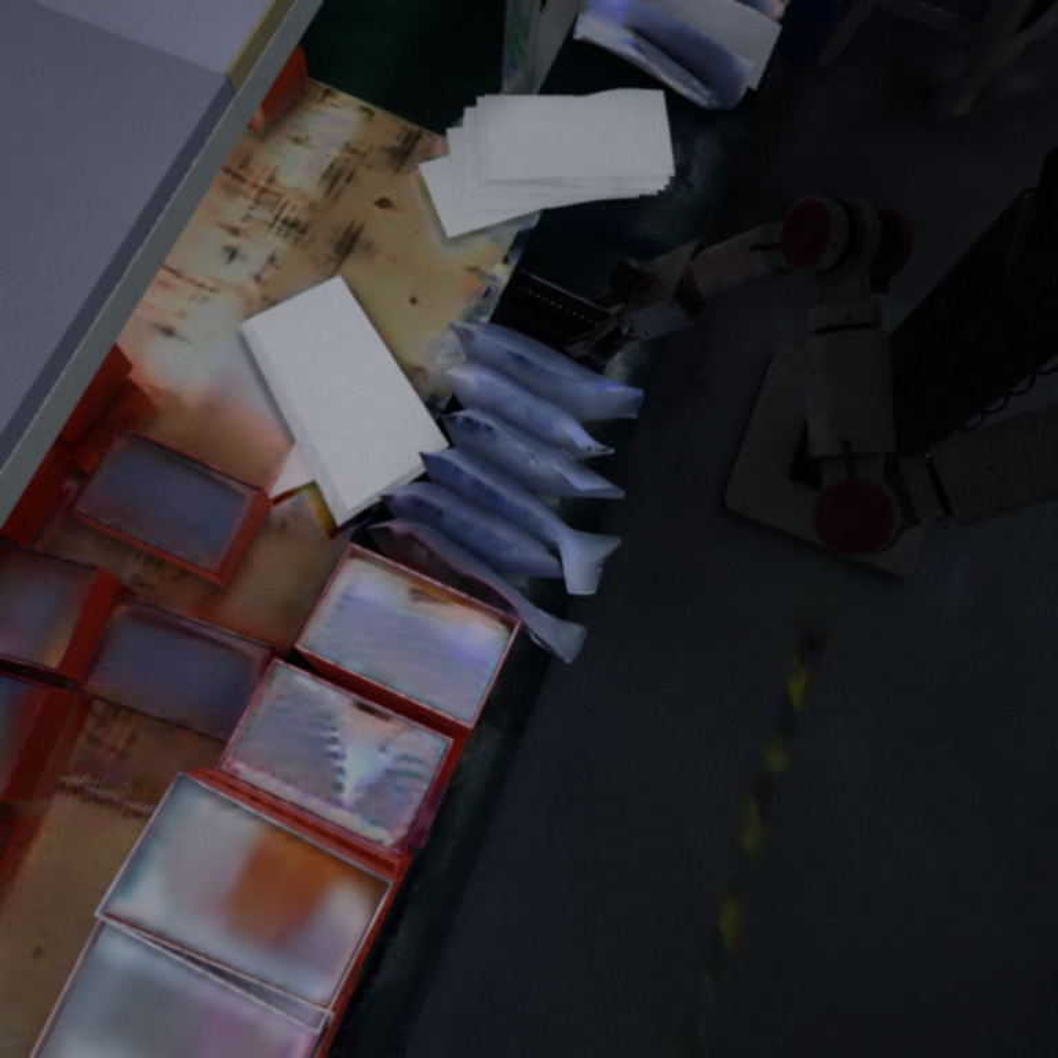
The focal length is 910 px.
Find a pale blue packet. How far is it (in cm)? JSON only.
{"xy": [535, 408], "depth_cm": 102.7}
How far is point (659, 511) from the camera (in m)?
1.912
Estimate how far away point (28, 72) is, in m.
0.573
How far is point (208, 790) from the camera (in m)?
0.687
